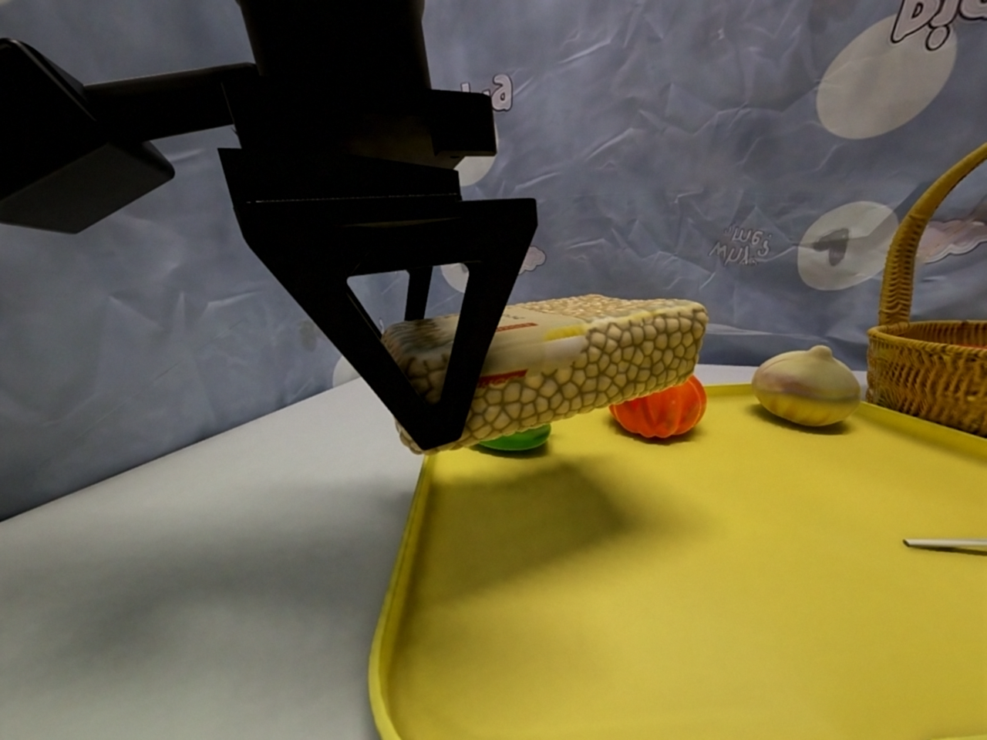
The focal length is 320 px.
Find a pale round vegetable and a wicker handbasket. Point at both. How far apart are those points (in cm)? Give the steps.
Pale round vegetable: pixel (783, 390), depth ≈ 29.9 cm
Wicker handbasket: pixel (903, 381), depth ≈ 28.8 cm
Gap in the image plane ≈ 9.7 cm
Depth gap = 29.9 − 28.8 = 1.1 cm
Distance = √(gap in the image plane² + depth gap²) = √(9.7² + 1.1²) = 9.8 cm
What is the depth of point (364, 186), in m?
0.07
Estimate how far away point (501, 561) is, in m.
0.17
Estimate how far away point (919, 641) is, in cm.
12.8
